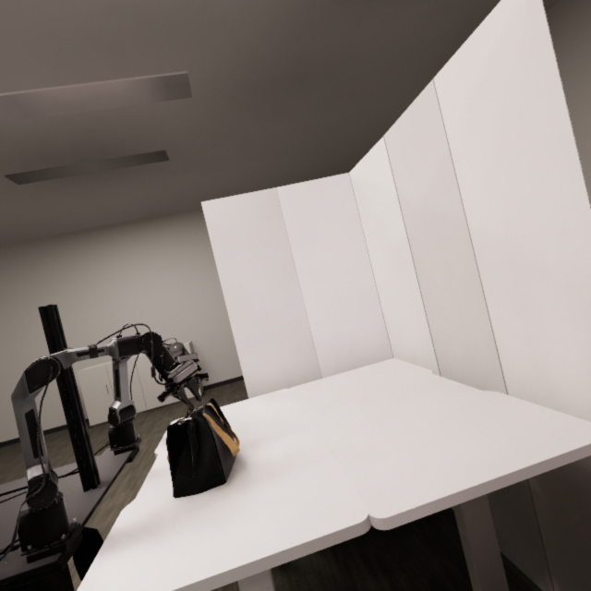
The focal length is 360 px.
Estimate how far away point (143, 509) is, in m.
0.98
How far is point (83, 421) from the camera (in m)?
1.18
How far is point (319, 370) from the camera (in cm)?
196.5
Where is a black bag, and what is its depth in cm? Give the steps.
Pixel: (211, 446)
Opposite edges: (197, 407), (209, 490)
Apparent size = sqrt((209 - 197)^2 + (490 - 407)^2) = 84 px
Physical size: about 24.3 cm
Distance = focal length * physical size / apparent size = 360 * 24.3 / 84 = 104.1 cm
